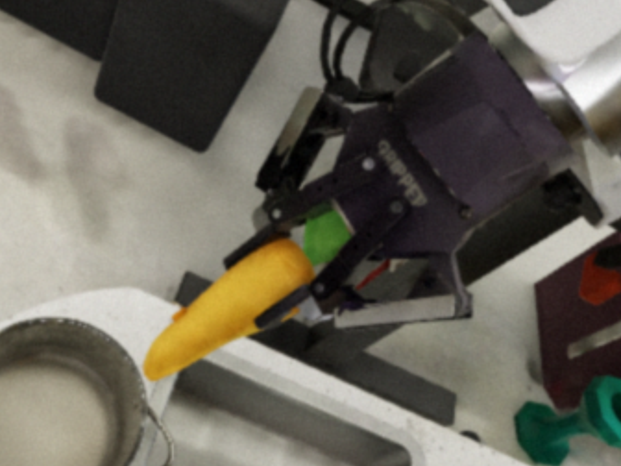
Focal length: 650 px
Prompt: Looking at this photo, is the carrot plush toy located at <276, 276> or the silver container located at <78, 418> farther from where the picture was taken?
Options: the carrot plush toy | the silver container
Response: the silver container

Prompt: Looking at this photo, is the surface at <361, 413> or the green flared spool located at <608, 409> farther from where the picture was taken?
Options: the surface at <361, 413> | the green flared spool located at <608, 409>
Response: the green flared spool located at <608, 409>

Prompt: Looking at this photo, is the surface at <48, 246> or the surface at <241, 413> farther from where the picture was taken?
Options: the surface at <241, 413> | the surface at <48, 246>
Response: the surface at <48, 246>

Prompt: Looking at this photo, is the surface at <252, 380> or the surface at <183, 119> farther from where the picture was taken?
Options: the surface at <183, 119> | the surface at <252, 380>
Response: the surface at <183, 119>

